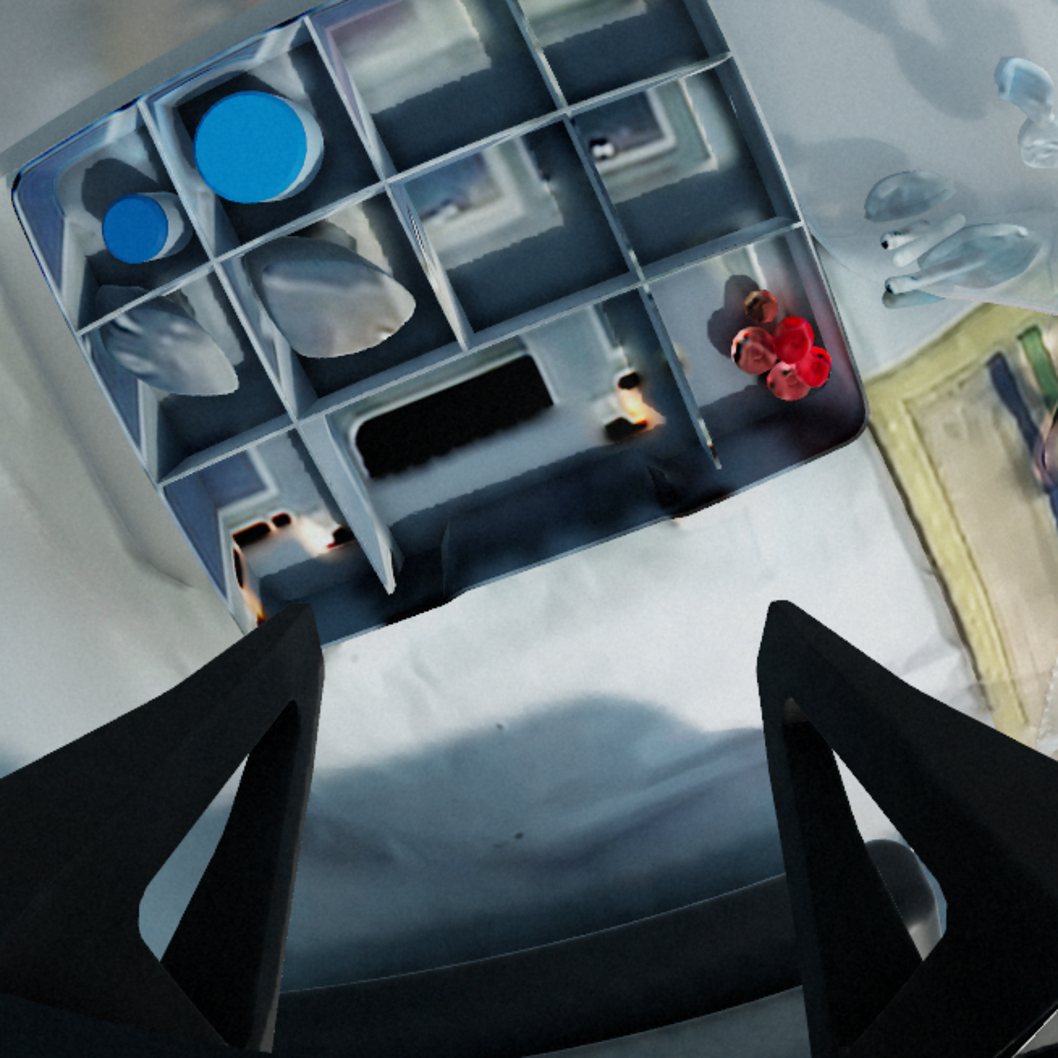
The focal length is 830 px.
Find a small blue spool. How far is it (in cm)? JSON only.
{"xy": [126, 227], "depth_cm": 28.8}
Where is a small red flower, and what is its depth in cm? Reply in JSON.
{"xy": [793, 347], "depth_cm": 32.4}
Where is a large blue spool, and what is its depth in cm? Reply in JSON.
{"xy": [251, 162], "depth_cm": 28.5}
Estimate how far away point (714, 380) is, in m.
0.35
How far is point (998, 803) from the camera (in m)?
0.06
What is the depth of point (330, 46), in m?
0.29
